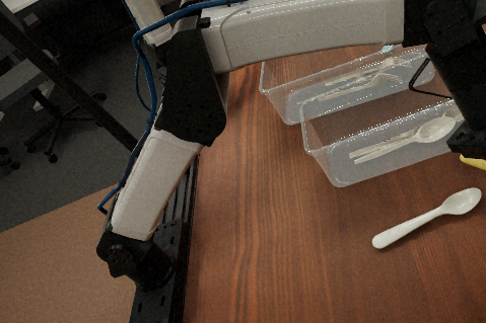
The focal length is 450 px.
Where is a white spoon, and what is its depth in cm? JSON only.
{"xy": [455, 206], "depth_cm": 60.4}
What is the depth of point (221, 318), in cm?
63.9
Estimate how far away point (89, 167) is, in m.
2.639
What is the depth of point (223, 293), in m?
0.668
